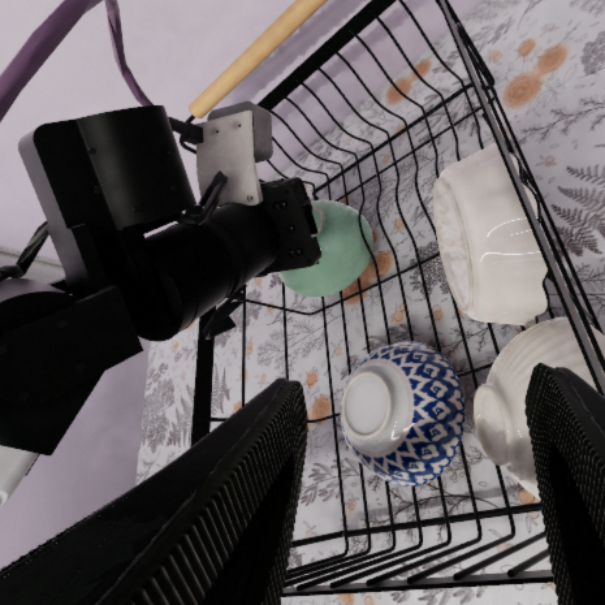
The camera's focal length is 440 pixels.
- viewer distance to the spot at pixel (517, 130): 386 millimeters
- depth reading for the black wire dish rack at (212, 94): 452 millimeters
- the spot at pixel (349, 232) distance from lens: 456 millimeters
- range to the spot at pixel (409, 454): 343 millimeters
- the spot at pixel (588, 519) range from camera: 72 millimeters
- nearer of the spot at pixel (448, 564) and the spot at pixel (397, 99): the spot at pixel (448, 564)
